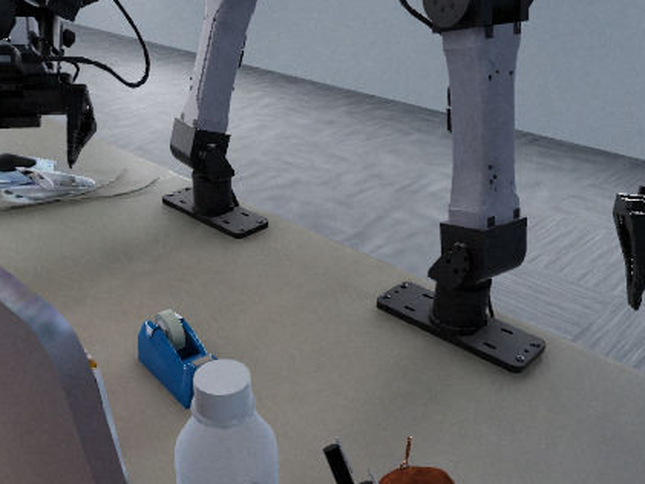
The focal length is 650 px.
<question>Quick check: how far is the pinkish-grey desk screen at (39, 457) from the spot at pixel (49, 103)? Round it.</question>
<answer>57 centimetres</answer>
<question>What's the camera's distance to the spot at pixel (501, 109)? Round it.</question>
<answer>66 centimetres</answer>
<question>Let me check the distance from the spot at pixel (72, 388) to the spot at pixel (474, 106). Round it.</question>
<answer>53 centimetres</answer>
